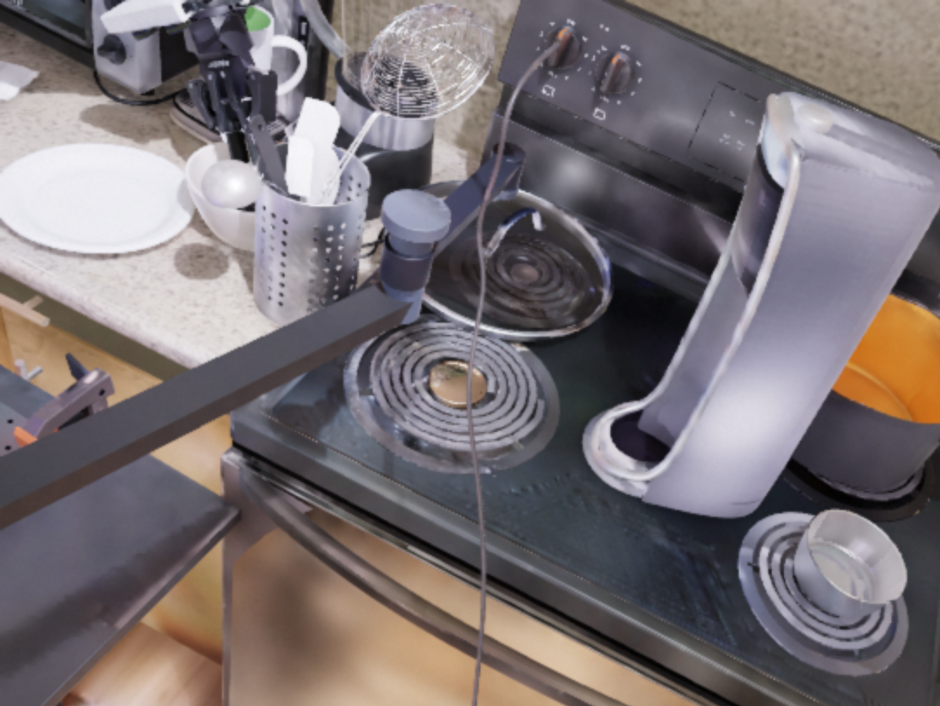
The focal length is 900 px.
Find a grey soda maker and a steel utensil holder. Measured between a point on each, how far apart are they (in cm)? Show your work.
Grey soda maker: pixel (687, 453), depth ≈ 89.7 cm
Steel utensil holder: pixel (354, 210), depth ≈ 96.5 cm
Difference in the image plane ≈ 43.1 cm
Depth difference = 96.5 - 89.7 = 6.8 cm
Distance = √(difference in the image plane² + depth difference²) = √(43.1² + 6.8²) = 43.6 cm
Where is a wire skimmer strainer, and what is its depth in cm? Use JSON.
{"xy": [363, 73], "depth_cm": 101.6}
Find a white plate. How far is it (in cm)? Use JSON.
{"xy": [87, 186], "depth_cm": 112.4}
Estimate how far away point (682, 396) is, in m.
0.970
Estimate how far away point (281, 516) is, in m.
0.886
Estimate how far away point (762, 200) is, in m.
0.737
